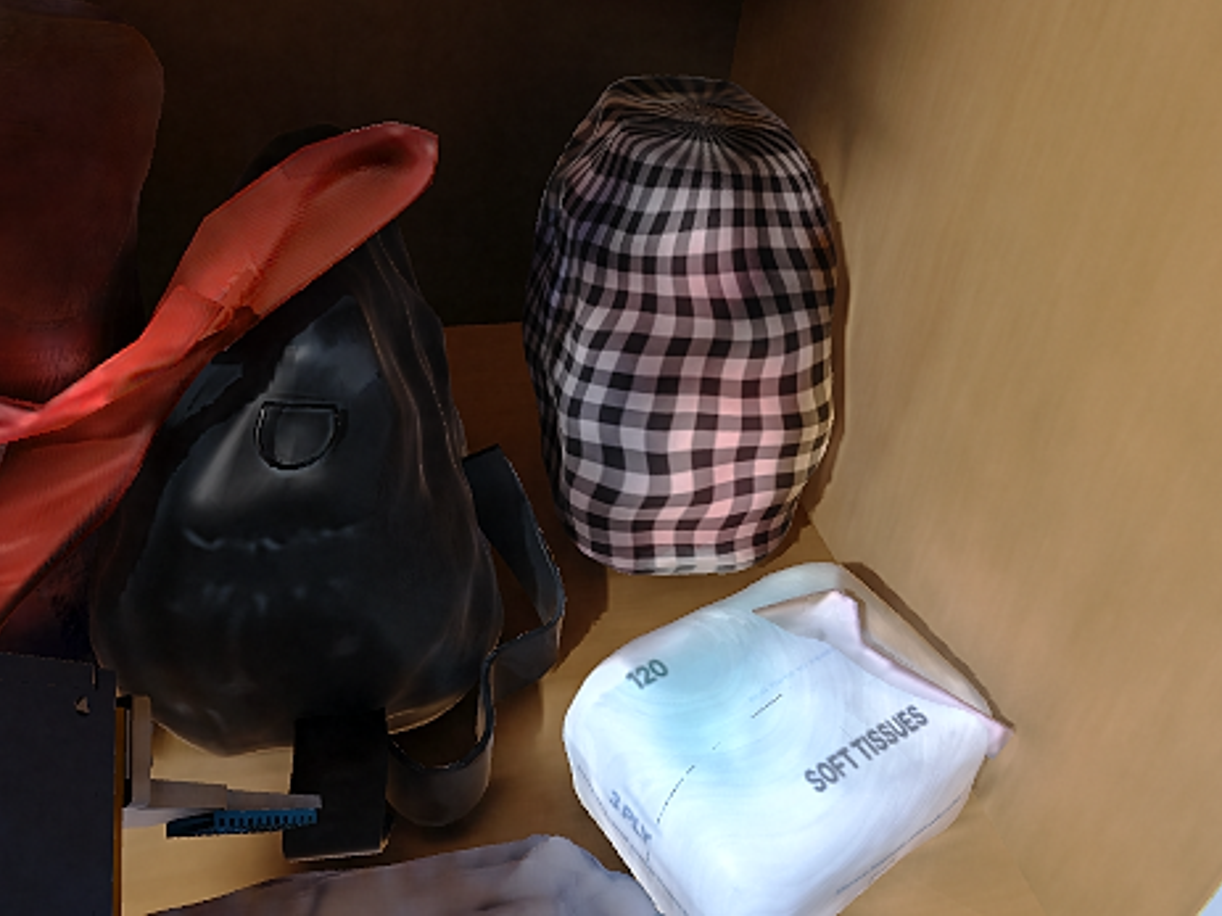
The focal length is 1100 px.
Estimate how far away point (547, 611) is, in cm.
49.4
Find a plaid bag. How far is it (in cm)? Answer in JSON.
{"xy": [729, 260], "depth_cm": 47.8}
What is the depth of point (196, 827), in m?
0.298
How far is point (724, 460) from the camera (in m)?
0.494
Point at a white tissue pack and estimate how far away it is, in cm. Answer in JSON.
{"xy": [748, 756], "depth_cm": 38.6}
